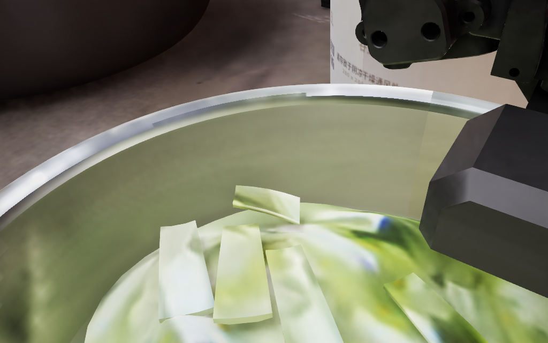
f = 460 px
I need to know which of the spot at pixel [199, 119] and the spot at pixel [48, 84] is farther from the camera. the spot at pixel [48, 84]
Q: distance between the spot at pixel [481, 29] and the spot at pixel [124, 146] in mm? 180 millimetres
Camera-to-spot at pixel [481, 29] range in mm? 150 millimetres
